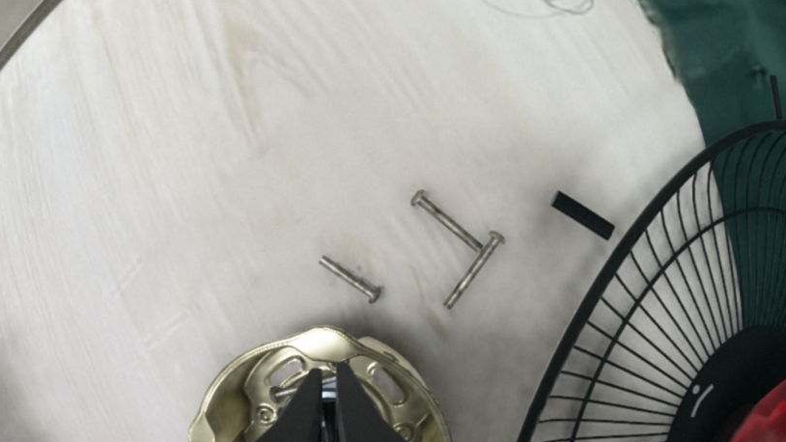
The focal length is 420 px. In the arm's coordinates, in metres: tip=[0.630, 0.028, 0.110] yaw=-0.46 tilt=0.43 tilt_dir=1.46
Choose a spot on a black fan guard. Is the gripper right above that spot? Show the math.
Black fan guard: pixel (730, 370)
Spot straight below the gripper: (338, 362)
Error right in the image: about 0.188 m
Error up in the image: about -0.017 m
Image right, in the arm's axes = (cos(yaw), sin(yaw)) = (cos(-0.46), sin(-0.46)) = (0.896, -0.444)
Image up, in the arm's axes = (-sin(yaw), cos(yaw)) = (0.444, 0.896)
Move = error right * image right + error up * image up = 0.188 * (0.896, -0.444) + (-0.017) * (0.444, 0.896) = (0.161, -0.099) m
New position = tip + move = (0.630, 0.028) + (0.161, -0.099) = (0.791, -0.071) m
Distance to move = sqrt(0.161^2 + (-0.099)^2) = 0.189 m
Lined up (within 0.02 m)? 0.189 >= 0.02, so no
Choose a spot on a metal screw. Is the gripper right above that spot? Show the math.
Metal screw: pixel (459, 230)
Spot straight below the gripper: (338, 362)
Error right in the image: about 0.041 m
Error up in the image: about 0.044 m
Image right, in the arm's axes = (cos(yaw), sin(yaw)) = (cos(-0.46), sin(-0.46)) = (0.896, -0.444)
Image up, in the arm's axes = (-sin(yaw), cos(yaw)) = (0.444, 0.896)
Move = error right * image right + error up * image up = 0.041 * (0.896, -0.444) + 0.044 * (0.444, 0.896) = (0.056, 0.021) m
New position = tip + move = (0.630, 0.028) + (0.056, 0.021) = (0.686, 0.049) m
Distance to move = sqrt(0.056^2 + 0.021^2) = 0.060 m
Lined up (within 0.02 m)? 0.060 >= 0.02, so no
